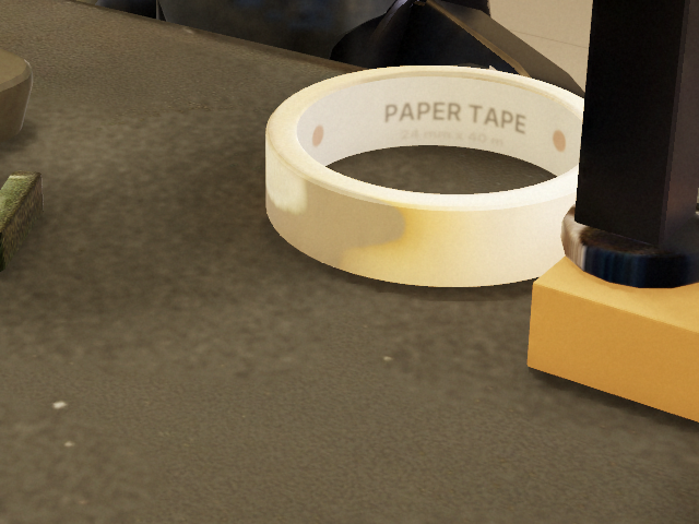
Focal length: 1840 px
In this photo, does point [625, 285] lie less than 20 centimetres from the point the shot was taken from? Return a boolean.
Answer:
false
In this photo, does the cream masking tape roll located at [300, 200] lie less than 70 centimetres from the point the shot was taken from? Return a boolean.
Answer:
true
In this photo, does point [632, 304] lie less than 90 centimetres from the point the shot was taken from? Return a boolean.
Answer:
true
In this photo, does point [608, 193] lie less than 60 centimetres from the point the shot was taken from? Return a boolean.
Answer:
true
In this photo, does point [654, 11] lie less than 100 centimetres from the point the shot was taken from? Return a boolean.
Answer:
true
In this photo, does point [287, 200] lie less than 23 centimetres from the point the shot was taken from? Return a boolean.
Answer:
false
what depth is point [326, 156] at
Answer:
Estimated at 51.2 centimetres.
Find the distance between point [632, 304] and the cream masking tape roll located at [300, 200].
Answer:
About 9.8 centimetres apart.
